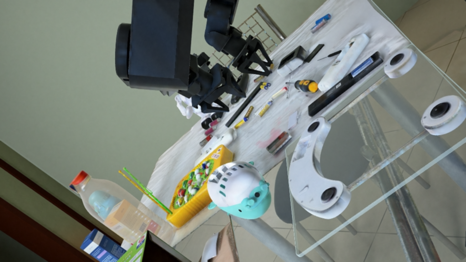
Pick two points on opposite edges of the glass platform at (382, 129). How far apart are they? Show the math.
Physical span ≈ 26.4 cm
Endpoints: (289, 195), (453, 80)
Apparent span = √((453 − 289)² + (195 − 80)²) = 200 px
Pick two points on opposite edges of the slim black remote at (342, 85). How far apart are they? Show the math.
Physical span ≈ 16.3 cm
Endpoints: (307, 114), (381, 55)
Apparent span = √((381 − 307)² + (114 − 55)²) = 95 px
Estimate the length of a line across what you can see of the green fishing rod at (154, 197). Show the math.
Physical span ≈ 14.7 cm
Endpoints: (123, 167), (172, 214)
Apparent span = √((172 − 123)² + (214 − 167)²) = 68 px
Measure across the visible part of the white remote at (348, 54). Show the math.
Physical span ≈ 13.9 cm
Endpoints: (322, 92), (364, 33)
Apparent span = √((364 − 322)² + (92 − 33)²) = 72 px
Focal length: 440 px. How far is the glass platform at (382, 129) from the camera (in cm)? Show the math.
Distance from the camera = focal length × physical span / apparent span = 440 × 26.4 / 200 = 58.1 cm
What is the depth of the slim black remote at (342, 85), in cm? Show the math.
Distance from the camera = focal length × physical span / apparent span = 440 × 16.3 / 95 = 75.5 cm
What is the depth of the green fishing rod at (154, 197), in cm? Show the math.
Distance from the camera = focal length × physical span / apparent span = 440 × 14.7 / 68 = 95.1 cm
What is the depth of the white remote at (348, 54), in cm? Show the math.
Distance from the camera = focal length × physical span / apparent span = 440 × 13.9 / 72 = 84.9 cm
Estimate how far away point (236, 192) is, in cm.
65.7
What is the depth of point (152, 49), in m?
0.609
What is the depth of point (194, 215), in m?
0.931
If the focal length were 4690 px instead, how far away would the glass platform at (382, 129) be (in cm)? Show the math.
Distance from the camera = focal length × physical span / apparent span = 4690 × 26.4 / 200 = 619.1 cm
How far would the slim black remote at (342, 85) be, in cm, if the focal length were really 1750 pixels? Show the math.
Distance from the camera = focal length × physical span / apparent span = 1750 × 16.3 / 95 = 300.3 cm
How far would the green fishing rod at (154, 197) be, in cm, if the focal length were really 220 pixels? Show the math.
Distance from the camera = focal length × physical span / apparent span = 220 × 14.7 / 68 = 47.6 cm
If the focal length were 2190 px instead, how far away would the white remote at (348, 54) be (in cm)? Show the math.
Distance from the camera = focal length × physical span / apparent span = 2190 × 13.9 / 72 = 422.8 cm
